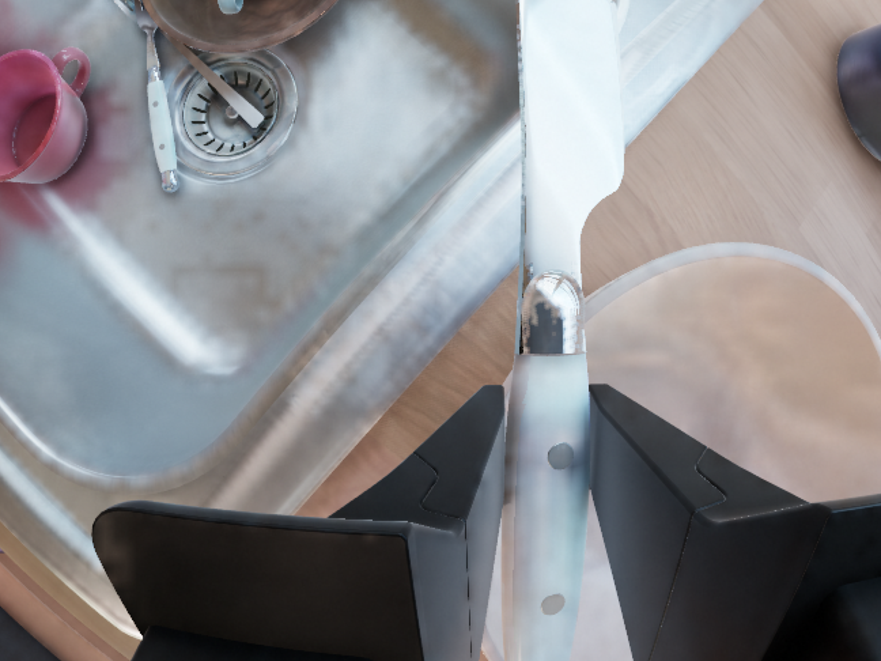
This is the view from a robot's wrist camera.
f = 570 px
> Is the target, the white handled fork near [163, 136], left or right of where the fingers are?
left
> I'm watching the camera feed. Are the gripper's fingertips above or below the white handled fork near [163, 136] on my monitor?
below
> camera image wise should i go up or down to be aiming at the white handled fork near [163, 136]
up
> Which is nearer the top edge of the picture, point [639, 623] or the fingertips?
the fingertips
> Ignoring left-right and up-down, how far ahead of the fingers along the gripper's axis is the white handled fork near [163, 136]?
292 mm
